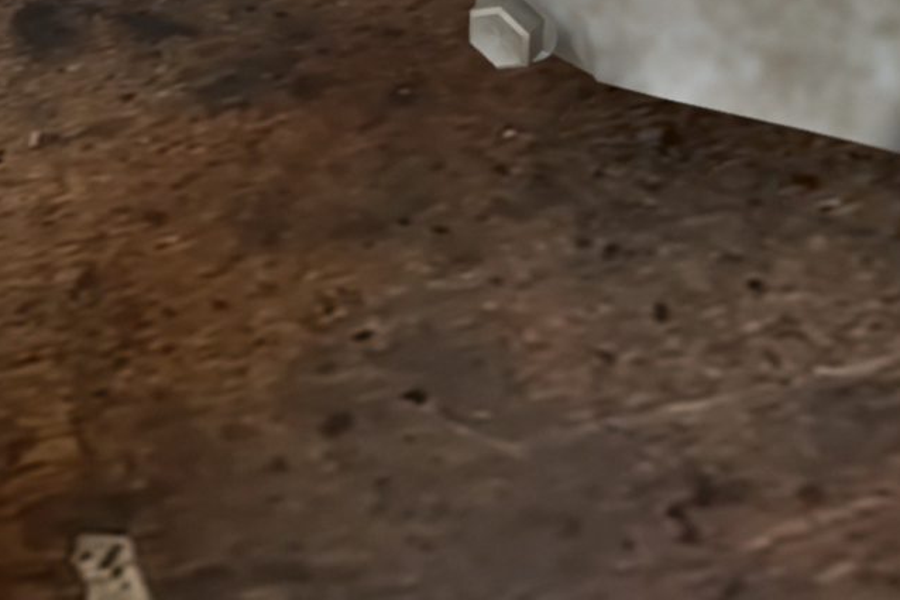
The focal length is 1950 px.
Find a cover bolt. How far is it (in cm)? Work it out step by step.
Location: (505, 41)
Opposite edges: (482, 54), (535, 0)
Apparent size = √((535 − 482)² + (54 − 0)²) = 76 px
True size ≈ 1.3 cm
Distance = focal length × true size ÷ apparent size = 1950 × 1.3 ÷ 76 = 33.4 cm
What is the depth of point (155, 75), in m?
0.360
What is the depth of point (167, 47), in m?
0.367
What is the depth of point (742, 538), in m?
0.261
